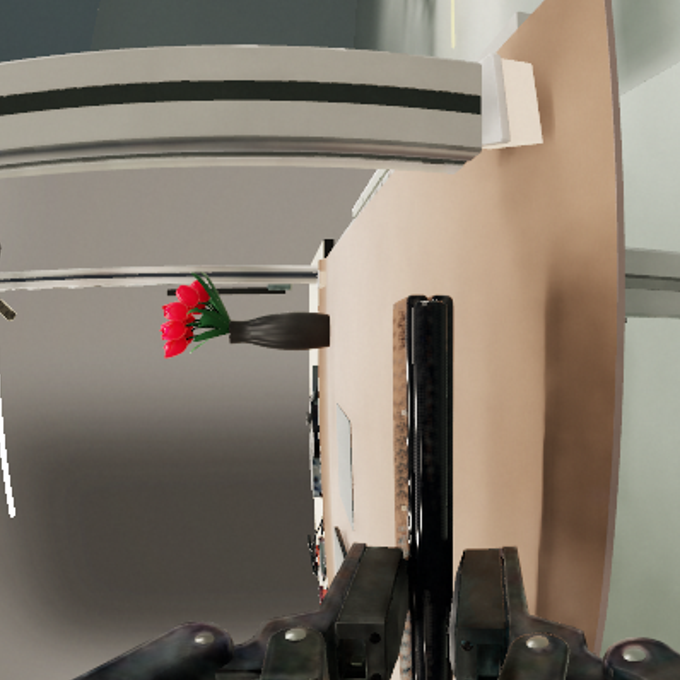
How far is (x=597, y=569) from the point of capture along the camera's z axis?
158 mm

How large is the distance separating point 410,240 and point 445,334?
0.290m

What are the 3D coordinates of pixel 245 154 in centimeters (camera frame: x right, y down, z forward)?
(-3.9, -7.3, 22.6)

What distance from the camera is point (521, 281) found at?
0.220m

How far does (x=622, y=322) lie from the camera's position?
152mm

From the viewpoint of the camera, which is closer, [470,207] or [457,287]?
[470,207]

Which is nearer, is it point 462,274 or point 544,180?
point 544,180

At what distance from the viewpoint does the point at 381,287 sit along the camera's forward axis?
21.65 inches

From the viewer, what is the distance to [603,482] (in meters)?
0.157

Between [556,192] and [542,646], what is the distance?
149 millimetres

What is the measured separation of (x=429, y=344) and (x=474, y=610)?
0.065m

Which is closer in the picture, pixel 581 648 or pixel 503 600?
pixel 581 648

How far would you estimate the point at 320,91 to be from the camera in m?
0.206

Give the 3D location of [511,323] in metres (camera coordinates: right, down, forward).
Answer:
(0.069, -0.007, 0.231)

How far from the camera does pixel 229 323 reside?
115.0cm

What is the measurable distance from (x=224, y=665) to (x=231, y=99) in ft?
0.597

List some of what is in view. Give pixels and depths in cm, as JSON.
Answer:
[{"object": "red tulip bouquet", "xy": [178, 332], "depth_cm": 108.8}, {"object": "black vase", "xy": [293, 337], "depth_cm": 114.3}]

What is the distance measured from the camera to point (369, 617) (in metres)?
0.120
